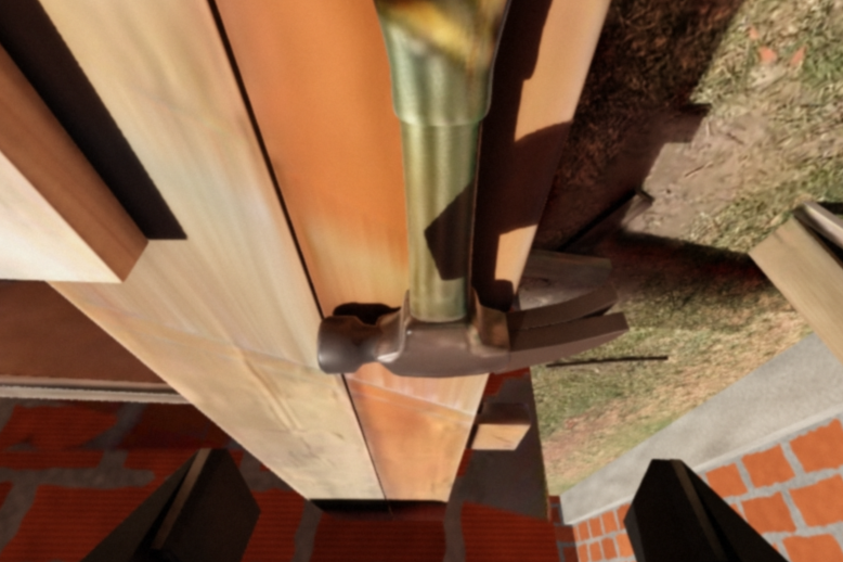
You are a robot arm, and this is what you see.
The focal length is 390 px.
Q: find the forward offset of point x=132, y=23 from the fingertips along the gripper's axis
A) 2.4 centimeters
B) 10.3 centimeters
C) 5.0 centimeters
D) 21.4 centimeters
A: C
Q: Does point x=132, y=23 lie left or right of the jaws?
A) right
B) left
A: B
Q: How far left/right must the TCP travel to sit in line with point x=26, y=131?
A) 11.4 centimeters right
B) 11.4 centimeters left
A: B
Q: Measure how far point x=245, y=397 is from the gripper's fingertips.
A) 36.6 centimeters
B) 56.6 centimeters
C) 23.7 centimeters
D) 15.3 centimeters
A: C
Q: Tell me how much farther the gripper must advance to line up with point x=26, y=131.
A) 6.5 centimeters
B) 4.5 centimeters
A: B
